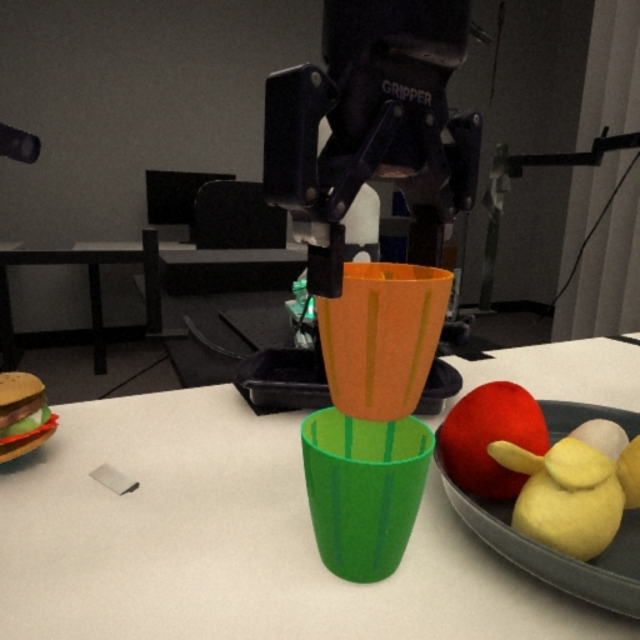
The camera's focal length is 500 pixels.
relative depth the green cup @ <389, 460> wrt the orange cup @ <405, 303> ... 7.6 cm
relative depth the point at <455, 280> wrt the point at <541, 626> ... 78.9 cm
relative depth the point at <279, 324> wrt the point at <84, 536> ... 71.2 cm
